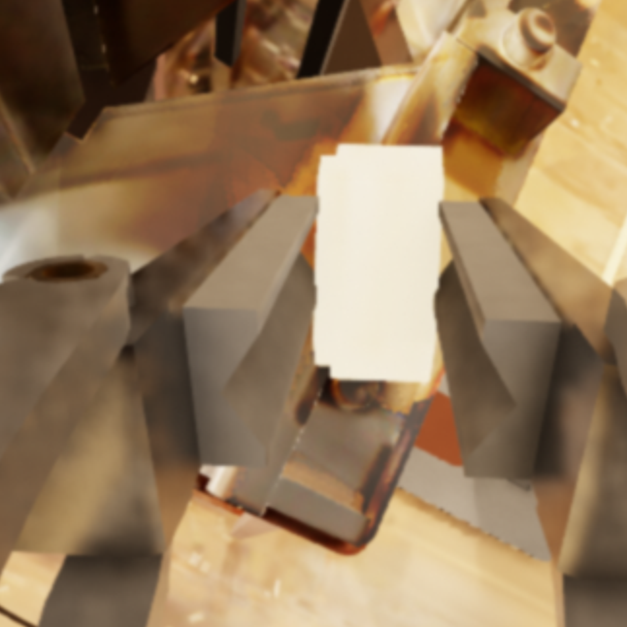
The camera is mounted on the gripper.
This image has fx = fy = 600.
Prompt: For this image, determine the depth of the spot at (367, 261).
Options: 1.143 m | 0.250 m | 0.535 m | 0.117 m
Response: 0.117 m

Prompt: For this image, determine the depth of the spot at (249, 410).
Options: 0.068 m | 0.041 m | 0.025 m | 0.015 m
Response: 0.068 m

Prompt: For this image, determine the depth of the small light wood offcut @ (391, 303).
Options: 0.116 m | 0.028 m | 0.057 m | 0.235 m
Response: 0.116 m

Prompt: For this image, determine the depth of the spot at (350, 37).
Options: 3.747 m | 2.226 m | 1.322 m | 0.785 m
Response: 1.322 m

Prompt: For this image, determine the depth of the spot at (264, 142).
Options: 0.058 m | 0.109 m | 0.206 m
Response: 0.206 m

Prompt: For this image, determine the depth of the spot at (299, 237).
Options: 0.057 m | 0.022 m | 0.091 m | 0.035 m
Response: 0.091 m

